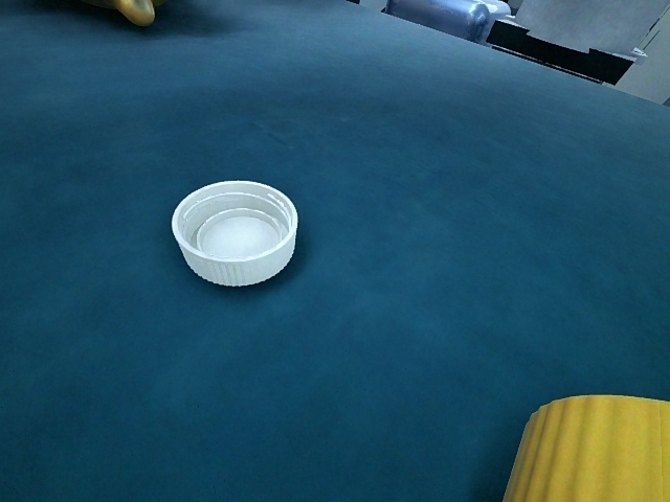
(1) What distance separates the white bottle cap at (230, 248) from the camera?
1: 7.0 inches
2: 4.5 inches
3: 2.9 inches
4: 10.9 inches
Solution: 3
(2) What distance separates pixel (179, 89) from the camera?
1: 5.4 inches
2: 2.6 inches
Solution: 1
(3) What distance separates pixel (30, 66) from the camera?
1: 5.0 inches
2: 2.3 inches
Solution: 1
(4) What distance separates pixel (141, 75) from the camera?
1: 24.8 inches
2: 5.5 inches
3: 9.1 inches
4: 15.0 inches
Solution: 2
(5) What distance separates pixel (20, 111) from the camera?
1: 4.1 inches
2: 7.7 inches
Solution: 1
(6) What distance separates pixel (369, 334) from the camera?
1: 2.6 inches
2: 1.6 inches
Solution: 1
